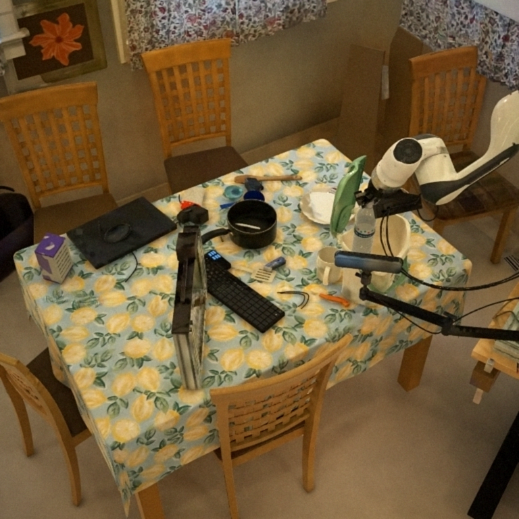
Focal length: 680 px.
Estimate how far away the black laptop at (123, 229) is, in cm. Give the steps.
Actual size ≈ 33.5 cm
Edges: (80, 251), (160, 211)
Apparent size = √((160 − 80)² + (251 − 211)²) = 89 px
Depth = focal length × actual size ÷ apparent size = 680 × 33.5 ÷ 89 = 256.0 cm
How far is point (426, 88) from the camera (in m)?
3.102
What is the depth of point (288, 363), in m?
2.097
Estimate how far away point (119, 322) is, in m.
2.189
